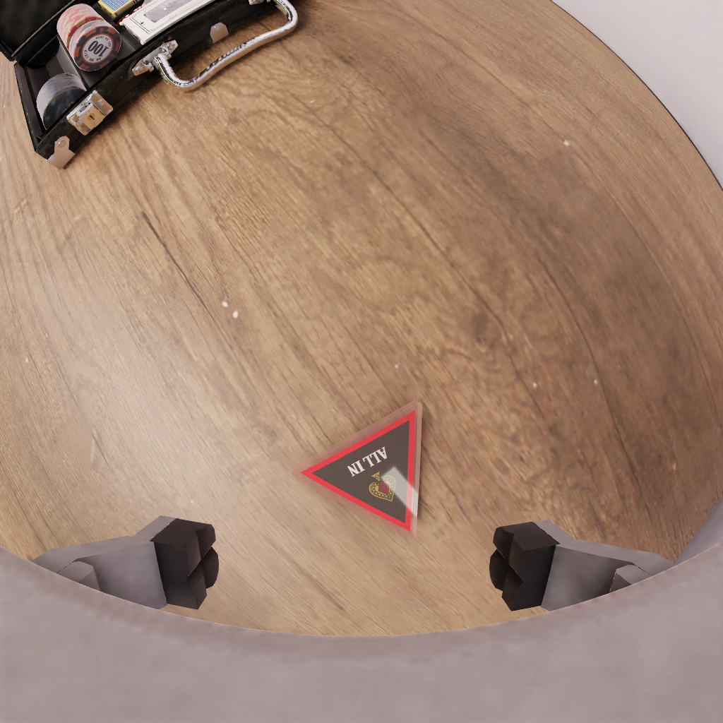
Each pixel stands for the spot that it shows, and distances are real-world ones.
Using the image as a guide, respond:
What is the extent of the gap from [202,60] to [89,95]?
0.08m

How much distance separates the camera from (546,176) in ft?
0.56

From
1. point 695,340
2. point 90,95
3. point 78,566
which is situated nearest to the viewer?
point 78,566

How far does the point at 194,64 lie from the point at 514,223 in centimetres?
24.0

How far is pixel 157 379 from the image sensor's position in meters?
0.16

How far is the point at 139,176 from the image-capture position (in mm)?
165

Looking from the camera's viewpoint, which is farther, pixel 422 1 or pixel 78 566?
pixel 422 1

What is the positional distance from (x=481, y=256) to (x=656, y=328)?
0.427 feet

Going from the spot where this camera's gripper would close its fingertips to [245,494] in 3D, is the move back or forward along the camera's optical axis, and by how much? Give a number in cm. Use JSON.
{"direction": "forward", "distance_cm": 8.2}

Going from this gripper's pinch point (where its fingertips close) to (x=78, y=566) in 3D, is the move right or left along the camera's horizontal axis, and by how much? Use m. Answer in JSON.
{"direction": "left", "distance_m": 0.050}

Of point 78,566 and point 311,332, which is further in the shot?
point 311,332

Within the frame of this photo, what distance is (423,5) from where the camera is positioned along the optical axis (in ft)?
0.56

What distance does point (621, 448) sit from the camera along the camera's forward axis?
16.8cm

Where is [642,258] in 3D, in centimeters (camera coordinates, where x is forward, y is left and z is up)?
(17.0, -18.0, 6.6)

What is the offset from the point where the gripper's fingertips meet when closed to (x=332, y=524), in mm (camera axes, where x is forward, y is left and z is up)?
(83, 13, -32)

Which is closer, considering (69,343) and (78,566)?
(78,566)

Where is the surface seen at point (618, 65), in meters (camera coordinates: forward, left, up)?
(0.174, -0.227, 0.262)

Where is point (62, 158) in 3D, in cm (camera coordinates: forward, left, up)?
(15.5, 20.8, 14.1)

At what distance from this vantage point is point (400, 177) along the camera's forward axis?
6.61 inches

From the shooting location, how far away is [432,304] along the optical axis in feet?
0.55

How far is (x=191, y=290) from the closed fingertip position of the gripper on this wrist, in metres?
0.15

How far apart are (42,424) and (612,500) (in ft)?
1.19

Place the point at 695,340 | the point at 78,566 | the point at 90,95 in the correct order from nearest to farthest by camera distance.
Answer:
the point at 78,566 < the point at 90,95 < the point at 695,340

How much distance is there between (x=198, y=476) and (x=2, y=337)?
190mm

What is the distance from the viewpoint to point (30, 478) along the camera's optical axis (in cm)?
16.0

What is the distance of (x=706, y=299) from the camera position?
0.17 meters

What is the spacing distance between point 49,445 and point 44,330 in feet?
0.24
